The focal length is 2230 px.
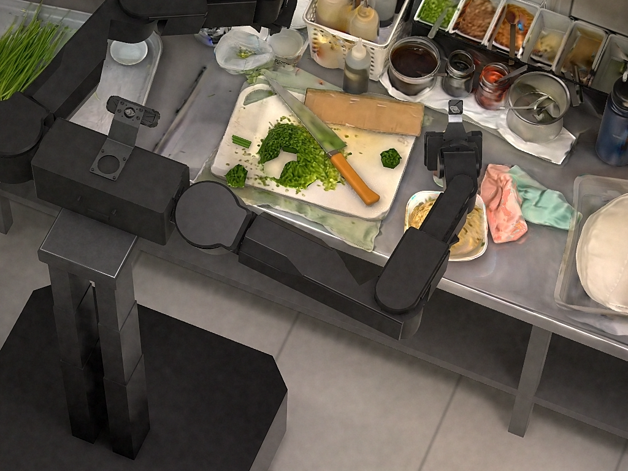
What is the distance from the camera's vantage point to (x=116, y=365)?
4311 mm

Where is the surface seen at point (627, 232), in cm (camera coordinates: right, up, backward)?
(60.0, 0.6, -425.7)

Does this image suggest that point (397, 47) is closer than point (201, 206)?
No

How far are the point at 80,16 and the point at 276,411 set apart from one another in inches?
36.92

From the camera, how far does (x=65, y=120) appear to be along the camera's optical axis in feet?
13.157

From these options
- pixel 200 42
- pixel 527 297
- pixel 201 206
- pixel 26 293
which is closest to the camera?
pixel 201 206

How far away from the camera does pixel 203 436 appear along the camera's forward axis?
4.708 meters

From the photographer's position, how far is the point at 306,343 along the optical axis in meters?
5.117

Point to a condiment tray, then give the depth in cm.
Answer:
(598,34), 444.0 cm

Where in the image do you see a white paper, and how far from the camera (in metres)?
[544, 150], 4.384 metres

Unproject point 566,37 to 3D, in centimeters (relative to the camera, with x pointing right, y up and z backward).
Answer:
(50.1, 39.4, -442.2)

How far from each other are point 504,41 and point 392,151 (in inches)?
13.13

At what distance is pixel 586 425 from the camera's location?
5031 millimetres

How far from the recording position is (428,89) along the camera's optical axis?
443.4 cm

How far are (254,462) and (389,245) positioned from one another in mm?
679

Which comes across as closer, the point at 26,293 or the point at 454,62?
the point at 454,62

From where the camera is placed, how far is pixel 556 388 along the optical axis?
4.837 meters

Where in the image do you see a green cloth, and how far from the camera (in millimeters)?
[546, 203], 4306 millimeters

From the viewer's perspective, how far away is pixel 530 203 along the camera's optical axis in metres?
4.315

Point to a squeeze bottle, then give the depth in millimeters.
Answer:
[353, 85], 4394 millimeters

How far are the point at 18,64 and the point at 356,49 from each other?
2.247 feet
